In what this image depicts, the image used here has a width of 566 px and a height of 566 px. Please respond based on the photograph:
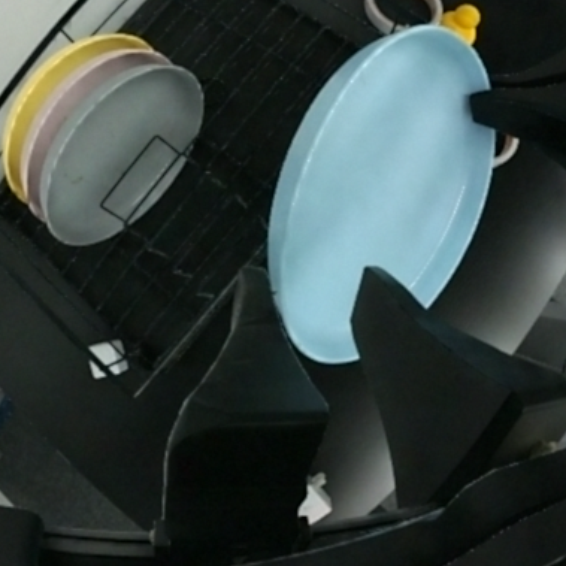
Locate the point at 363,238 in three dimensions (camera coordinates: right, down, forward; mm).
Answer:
(43, -23, 225)

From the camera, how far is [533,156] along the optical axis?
0.435 metres

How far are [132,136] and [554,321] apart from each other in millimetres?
778

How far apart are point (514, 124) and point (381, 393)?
194mm

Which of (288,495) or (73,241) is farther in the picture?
(73,241)

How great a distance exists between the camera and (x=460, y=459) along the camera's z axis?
0.266 feet

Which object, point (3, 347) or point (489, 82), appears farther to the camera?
point (3, 347)

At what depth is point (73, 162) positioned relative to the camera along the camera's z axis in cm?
30.0

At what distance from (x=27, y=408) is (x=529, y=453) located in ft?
1.759

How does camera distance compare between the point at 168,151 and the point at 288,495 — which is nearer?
the point at 288,495

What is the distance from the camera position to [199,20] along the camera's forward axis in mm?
431

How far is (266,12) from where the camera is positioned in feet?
1.408

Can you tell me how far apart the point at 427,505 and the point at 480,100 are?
223 millimetres

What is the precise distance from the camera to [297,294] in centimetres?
21.1

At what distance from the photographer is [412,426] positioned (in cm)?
10.1

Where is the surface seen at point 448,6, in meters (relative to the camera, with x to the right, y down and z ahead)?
(0.224, -0.330, 0.435)

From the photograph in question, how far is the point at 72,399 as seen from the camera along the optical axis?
0.449 meters

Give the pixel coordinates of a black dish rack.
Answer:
(217,203)
